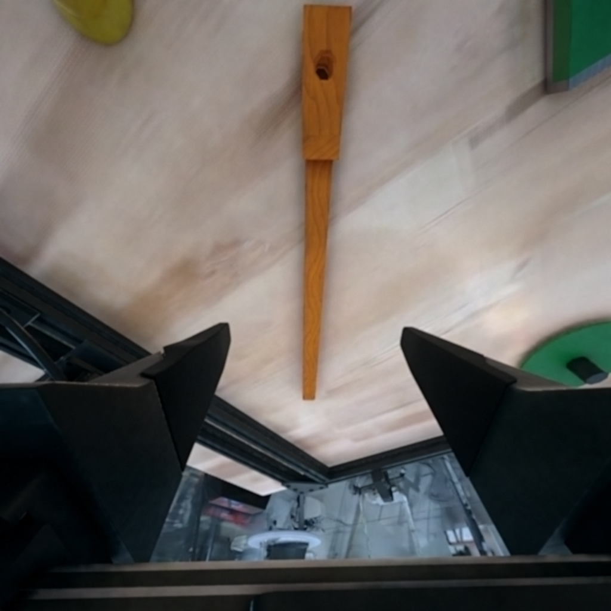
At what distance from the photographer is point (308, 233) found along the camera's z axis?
141 mm

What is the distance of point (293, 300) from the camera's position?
0.635ft

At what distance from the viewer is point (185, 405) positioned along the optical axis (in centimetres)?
7.1

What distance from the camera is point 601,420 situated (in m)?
0.042

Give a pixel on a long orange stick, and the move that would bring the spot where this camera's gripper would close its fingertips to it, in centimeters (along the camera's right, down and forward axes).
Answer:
(318, 46), offset (-0.2, -11.8, -2.0)

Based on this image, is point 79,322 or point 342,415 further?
point 342,415

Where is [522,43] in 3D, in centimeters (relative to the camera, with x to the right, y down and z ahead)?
(10.4, -12.6, 11.0)

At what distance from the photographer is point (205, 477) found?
0.533m

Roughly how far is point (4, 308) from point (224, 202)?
6.82 inches

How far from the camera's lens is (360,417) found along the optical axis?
1.001ft

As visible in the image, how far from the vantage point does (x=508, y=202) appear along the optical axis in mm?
152

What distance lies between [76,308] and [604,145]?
1.255ft

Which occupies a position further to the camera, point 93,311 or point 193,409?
point 93,311

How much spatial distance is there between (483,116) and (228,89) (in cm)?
13.8

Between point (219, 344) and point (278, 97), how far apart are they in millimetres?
129

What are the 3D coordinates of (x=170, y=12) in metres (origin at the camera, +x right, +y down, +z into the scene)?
(-0.060, -0.131, 0.102)

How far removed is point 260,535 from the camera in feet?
4.212

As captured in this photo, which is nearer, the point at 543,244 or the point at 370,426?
the point at 543,244
